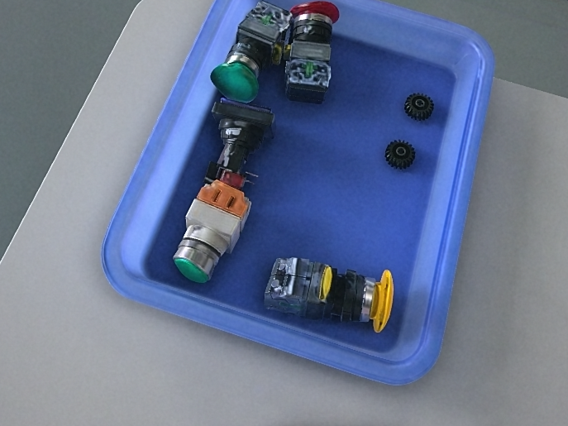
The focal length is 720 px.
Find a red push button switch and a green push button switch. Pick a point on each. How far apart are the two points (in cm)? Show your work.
Red push button switch: at (302, 76), depth: about 53.5 cm
Green push button switch: at (234, 75), depth: about 52.0 cm
Gap across the image: about 4.9 cm
Depth gap = 53.5 - 52.0 = 1.5 cm
Distance = sqrt(gap across the image^2 + depth gap^2) = sqrt(4.9^2 + 1.5^2) = 5.1 cm
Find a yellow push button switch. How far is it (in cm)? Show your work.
Position in the image: (291, 279)
Edges: (269, 279), (392, 303)
Size in the image = sqrt((392 - 269)^2 + (303 - 279)^2) = 125 px
True size: about 7.7 cm
Distance from the camera = focal length * true size / size in the image = 720 * 7.7 / 125 = 44.4 cm
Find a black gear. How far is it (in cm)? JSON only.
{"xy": [404, 156], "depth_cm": 53.0}
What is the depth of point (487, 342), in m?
0.48
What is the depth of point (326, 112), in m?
0.55
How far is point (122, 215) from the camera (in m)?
0.46
